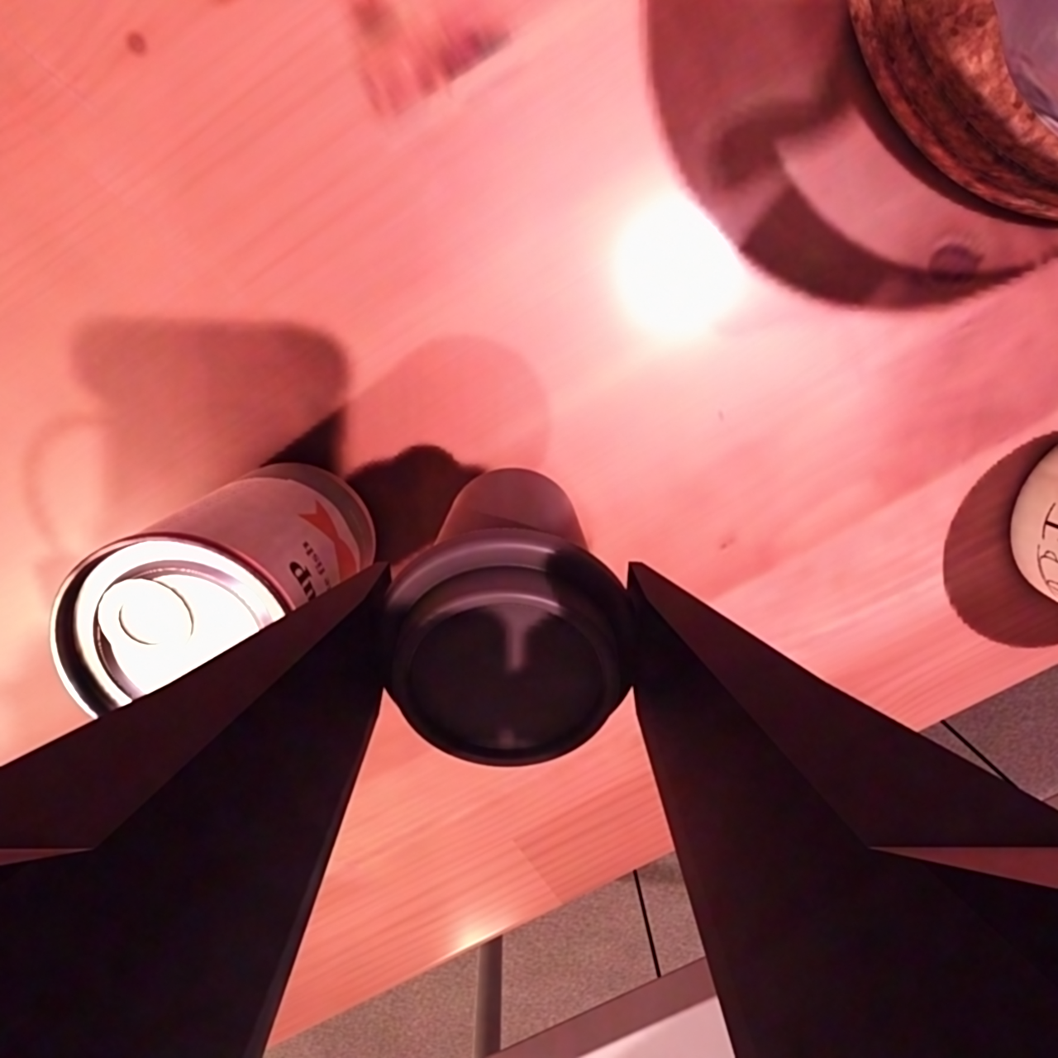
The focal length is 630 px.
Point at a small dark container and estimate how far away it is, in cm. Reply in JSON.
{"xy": [508, 666], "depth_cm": 8.0}
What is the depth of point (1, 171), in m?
0.185
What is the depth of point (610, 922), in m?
1.252
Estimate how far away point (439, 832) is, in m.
0.261
